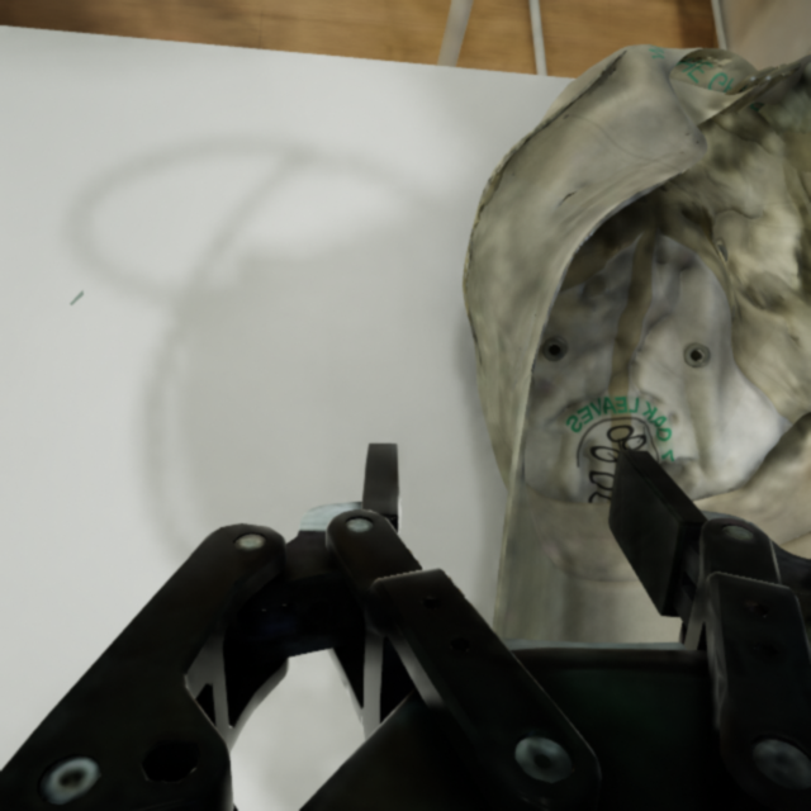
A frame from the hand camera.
fingertips → point (10, 442) (millimetres):
174
fingertips → point (290, 525) (millimetres):
98
fingertips → point (29, 123) (millimetres):
223
